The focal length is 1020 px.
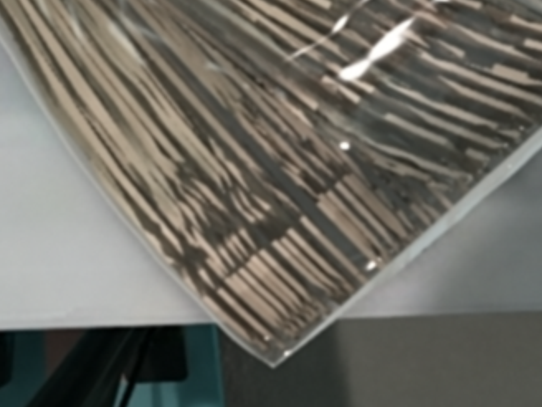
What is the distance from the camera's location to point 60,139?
375 millimetres

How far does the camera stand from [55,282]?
1.226ft

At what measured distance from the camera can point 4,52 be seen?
37.6 cm

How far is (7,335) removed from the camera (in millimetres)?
1059

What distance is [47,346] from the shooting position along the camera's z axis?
109.6 centimetres

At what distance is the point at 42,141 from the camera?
375 millimetres

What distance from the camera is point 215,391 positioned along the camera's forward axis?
3.568 ft

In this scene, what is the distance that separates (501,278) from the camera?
367 mm
